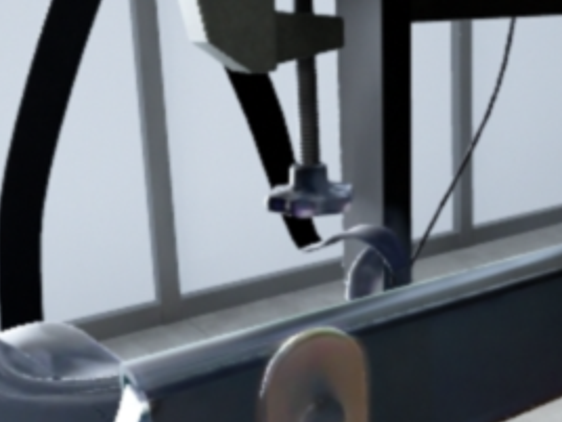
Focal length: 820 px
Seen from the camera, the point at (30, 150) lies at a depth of 401 mm.
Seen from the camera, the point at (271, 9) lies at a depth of 338 mm.
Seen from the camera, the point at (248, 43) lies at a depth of 337 mm.
